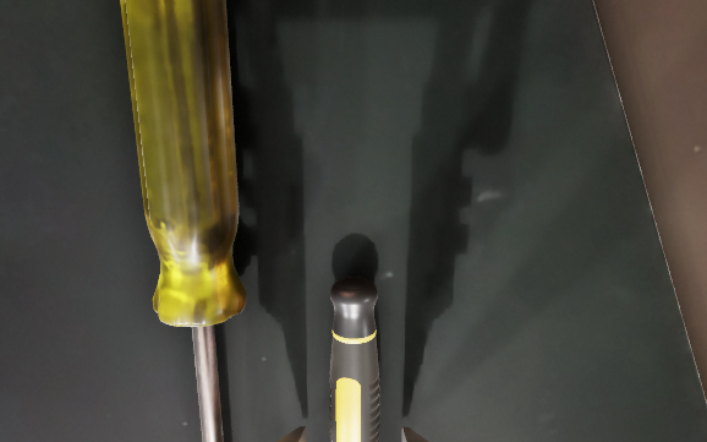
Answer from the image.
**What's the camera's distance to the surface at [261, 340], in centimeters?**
The surface at [261, 340] sits about 17.5cm away.

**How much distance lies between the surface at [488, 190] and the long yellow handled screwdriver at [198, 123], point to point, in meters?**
About 0.076m.

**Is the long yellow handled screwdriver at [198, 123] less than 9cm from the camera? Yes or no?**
no

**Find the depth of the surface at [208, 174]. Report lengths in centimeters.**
14.0cm, roughly.

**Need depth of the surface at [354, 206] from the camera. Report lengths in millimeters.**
162mm or so.

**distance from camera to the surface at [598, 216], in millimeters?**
About 162mm from the camera.

